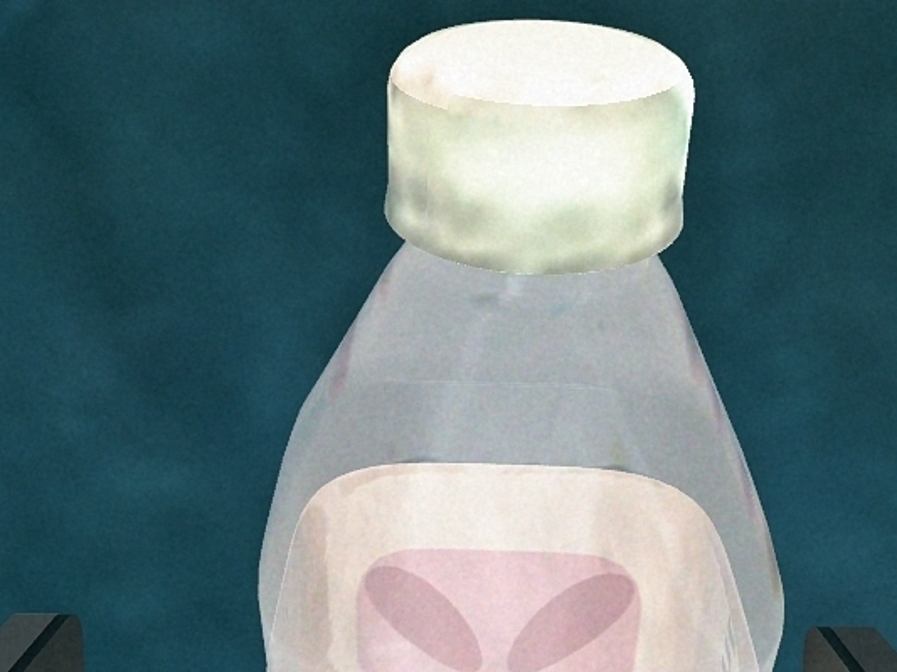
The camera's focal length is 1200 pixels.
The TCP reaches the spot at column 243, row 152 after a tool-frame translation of 2.6 cm to the left, 6.4 cm up and 1.9 cm forward.
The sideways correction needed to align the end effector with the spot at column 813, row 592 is 5.8 cm to the right.
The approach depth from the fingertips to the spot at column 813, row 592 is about 4.3 cm.
